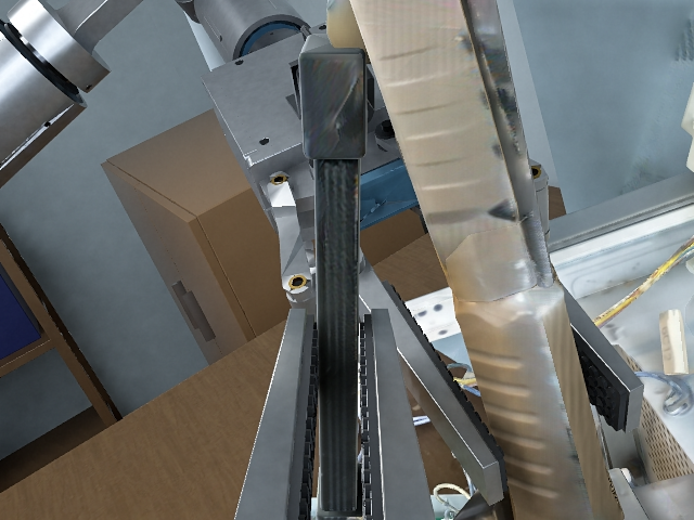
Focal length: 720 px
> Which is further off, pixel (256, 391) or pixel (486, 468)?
pixel (256, 391)
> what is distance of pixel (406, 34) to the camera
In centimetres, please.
14.5
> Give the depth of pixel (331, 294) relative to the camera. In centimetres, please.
17.9
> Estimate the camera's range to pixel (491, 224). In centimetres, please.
16.6
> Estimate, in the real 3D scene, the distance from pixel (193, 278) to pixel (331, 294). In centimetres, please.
149.7
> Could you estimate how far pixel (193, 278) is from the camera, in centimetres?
163.6
